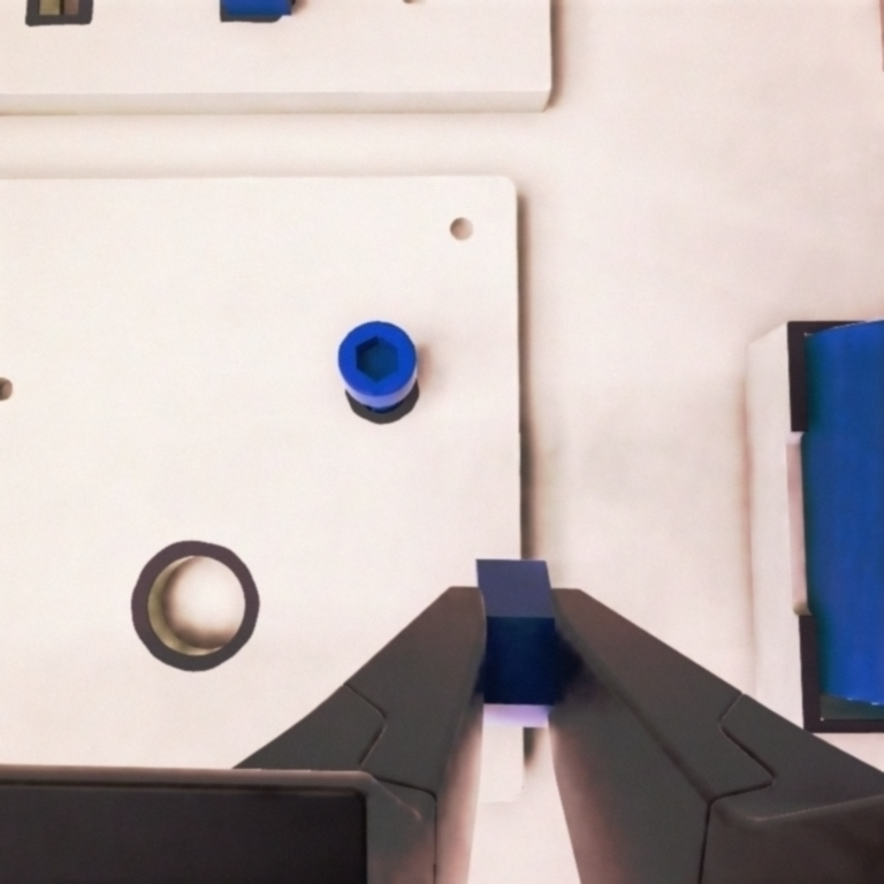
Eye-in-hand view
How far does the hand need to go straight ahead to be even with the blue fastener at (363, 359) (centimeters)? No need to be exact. 4 cm.
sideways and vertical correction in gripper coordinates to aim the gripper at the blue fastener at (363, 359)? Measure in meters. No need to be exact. Left by 0.02 m, up by 0.03 m.
